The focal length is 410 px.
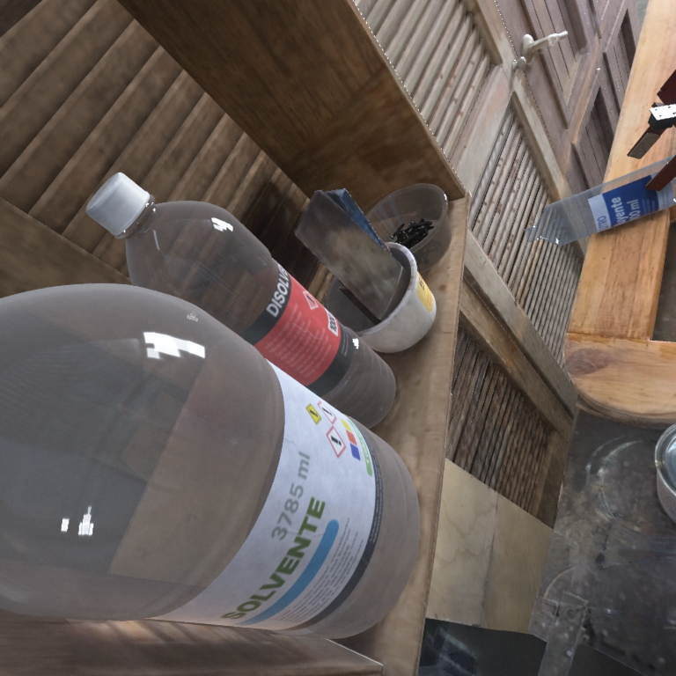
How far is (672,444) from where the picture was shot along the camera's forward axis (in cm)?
44.8

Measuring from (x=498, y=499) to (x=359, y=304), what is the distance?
30.87 inches

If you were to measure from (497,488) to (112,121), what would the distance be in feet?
3.413

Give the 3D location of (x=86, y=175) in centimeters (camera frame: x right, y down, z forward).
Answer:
(-24.3, -15.7, 39.6)

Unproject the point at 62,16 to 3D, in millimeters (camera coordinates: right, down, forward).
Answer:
(-254, -297, 378)

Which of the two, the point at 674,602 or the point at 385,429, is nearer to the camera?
the point at 385,429

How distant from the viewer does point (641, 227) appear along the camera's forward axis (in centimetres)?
67.6

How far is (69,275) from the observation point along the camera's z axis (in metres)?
0.374

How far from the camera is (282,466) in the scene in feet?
0.647

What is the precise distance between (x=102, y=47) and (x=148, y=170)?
0.380ft

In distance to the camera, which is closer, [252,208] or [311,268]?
[252,208]

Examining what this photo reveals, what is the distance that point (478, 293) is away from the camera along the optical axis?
883 mm

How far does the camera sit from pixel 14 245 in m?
0.347

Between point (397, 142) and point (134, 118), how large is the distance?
27.3 cm

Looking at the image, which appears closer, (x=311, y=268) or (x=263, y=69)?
(x=263, y=69)

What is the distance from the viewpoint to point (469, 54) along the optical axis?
2.686 feet

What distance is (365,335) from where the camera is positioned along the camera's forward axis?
0.367m

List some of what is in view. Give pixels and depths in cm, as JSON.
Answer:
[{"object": "sandpaper sheets", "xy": [371, 265], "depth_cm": 35.3}, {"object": "varnish can", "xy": [663, 482], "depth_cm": 43.4}, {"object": "large clear bottle", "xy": [147, 434], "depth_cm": 14.8}]
